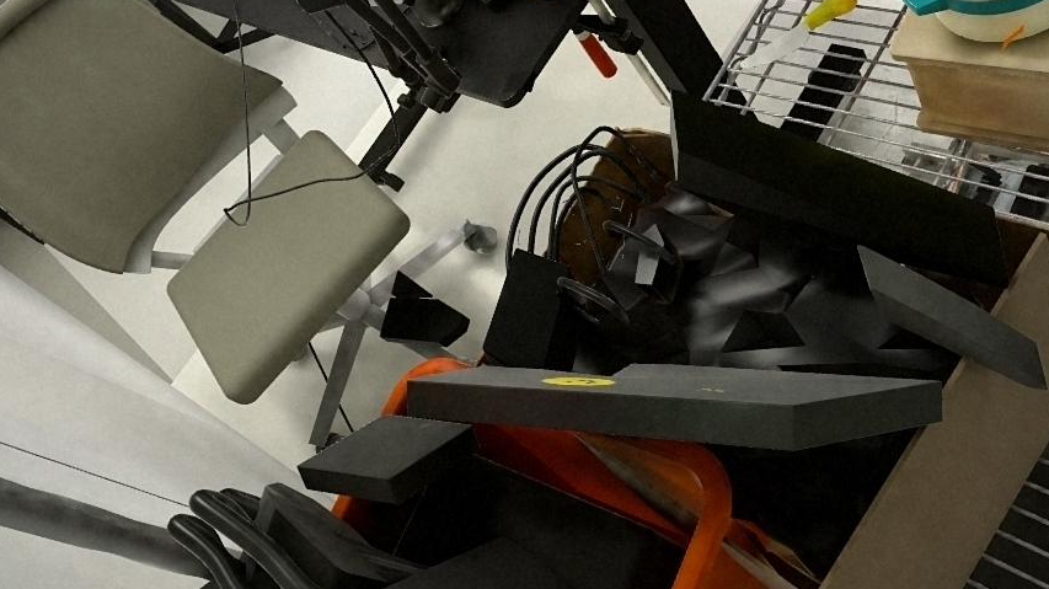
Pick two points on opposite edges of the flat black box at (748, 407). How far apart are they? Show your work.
Physical size ≈ 30.3 cm
Opposite edges: (407, 387), (943, 420)
Apparent size = √((943 - 407)² + (420 - 387)²) = 537 px
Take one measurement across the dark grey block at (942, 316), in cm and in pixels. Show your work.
Physical size ≈ 10.0 cm
Opposite edges: (867, 278), (1042, 366)
Apparent size = √((1042 - 867)² + (366 - 278)²) = 196 px
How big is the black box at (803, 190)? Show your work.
Physical size ≈ 20.7 cm
Opposite edges: (671, 142), (1005, 265)
Apparent size = √((1005 - 671)² + (265 - 142)²) = 356 px
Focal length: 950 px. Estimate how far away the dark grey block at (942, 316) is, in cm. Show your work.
Distance = focal length × physical size / apparent size = 950 × 10.0 / 196 = 48.5 cm
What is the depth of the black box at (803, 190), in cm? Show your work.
Distance = focal length × physical size / apparent size = 950 × 20.7 / 356 = 55.2 cm
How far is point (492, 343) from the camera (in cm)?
62.9
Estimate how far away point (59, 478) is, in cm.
96.9
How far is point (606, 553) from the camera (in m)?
0.57
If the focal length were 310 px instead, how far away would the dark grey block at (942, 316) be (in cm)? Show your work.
Distance = focal length × physical size / apparent size = 310 × 10.0 / 196 = 15.8 cm
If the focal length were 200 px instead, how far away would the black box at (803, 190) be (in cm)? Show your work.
Distance = focal length × physical size / apparent size = 200 × 20.7 / 356 = 11.6 cm
